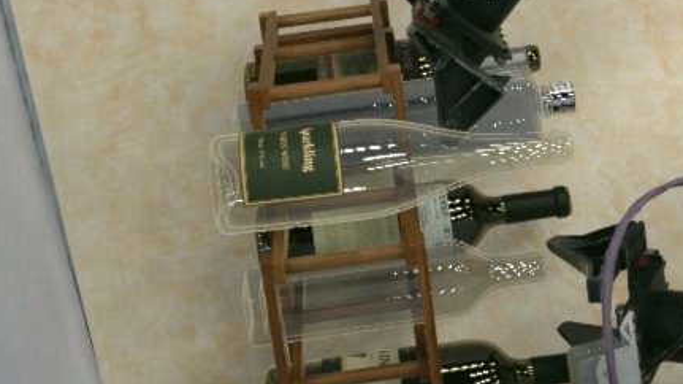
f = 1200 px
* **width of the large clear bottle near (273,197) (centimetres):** 7.7
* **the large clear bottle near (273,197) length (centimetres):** 29.8
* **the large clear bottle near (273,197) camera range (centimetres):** 95.5
